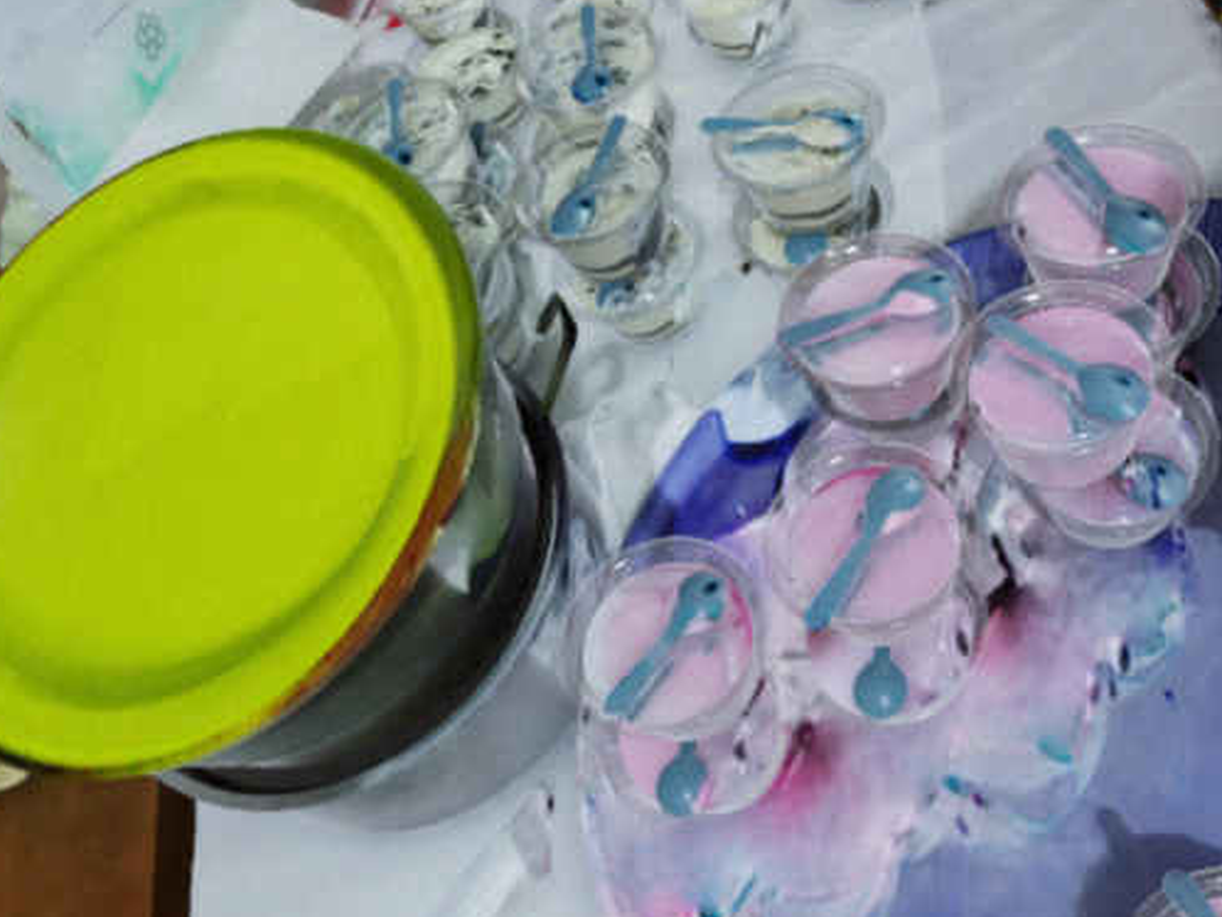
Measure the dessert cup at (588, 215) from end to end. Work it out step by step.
Physical span: about 7.6 cm
Opposite edges: (588, 123), (588, 282)
Span in the image = 282 - 123 = 159 px
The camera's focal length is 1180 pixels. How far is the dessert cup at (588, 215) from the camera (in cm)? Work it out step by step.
Distance from the camera = focal length * physical span / span in the image = 1180 * 7.6 / 159 = 56.4 cm
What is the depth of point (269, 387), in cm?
41.4
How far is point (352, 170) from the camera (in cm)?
42.8
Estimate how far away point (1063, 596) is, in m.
0.49
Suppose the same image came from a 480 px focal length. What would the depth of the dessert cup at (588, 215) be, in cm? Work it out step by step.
Distance from the camera = focal length * physical span / span in the image = 480 * 7.6 / 159 = 22.9 cm
